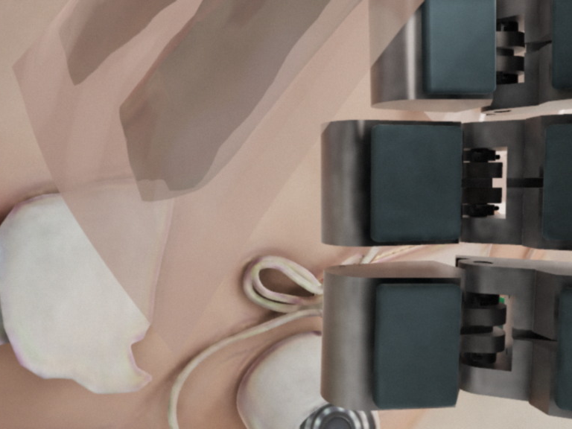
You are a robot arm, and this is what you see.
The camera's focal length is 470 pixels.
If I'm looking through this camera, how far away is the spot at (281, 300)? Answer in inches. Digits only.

11.8

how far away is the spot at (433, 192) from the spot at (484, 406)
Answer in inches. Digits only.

16.6

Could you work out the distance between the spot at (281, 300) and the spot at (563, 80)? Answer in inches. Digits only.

9.0

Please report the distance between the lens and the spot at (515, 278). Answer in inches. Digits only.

3.6

